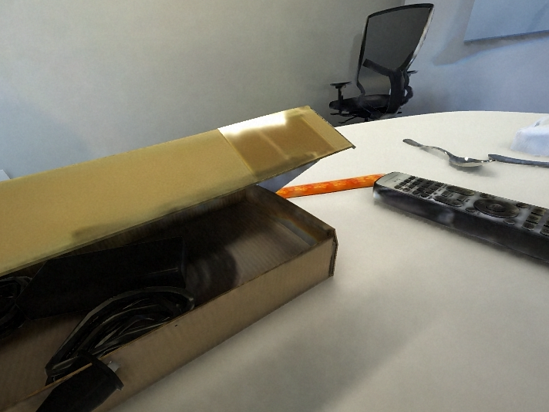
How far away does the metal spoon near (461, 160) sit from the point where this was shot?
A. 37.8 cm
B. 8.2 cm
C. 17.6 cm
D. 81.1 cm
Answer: A.
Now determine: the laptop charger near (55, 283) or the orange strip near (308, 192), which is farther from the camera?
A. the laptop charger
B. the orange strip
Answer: B.
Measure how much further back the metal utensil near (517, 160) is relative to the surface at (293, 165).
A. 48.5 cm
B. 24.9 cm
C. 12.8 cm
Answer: B.
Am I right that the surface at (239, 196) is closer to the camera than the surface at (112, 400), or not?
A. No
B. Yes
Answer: A.
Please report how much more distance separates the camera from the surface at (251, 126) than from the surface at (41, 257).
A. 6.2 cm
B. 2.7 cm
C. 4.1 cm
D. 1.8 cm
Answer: A.
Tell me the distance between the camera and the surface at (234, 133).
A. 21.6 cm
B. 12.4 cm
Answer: B.
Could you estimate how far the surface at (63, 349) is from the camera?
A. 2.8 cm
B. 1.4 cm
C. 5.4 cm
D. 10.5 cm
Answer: D.
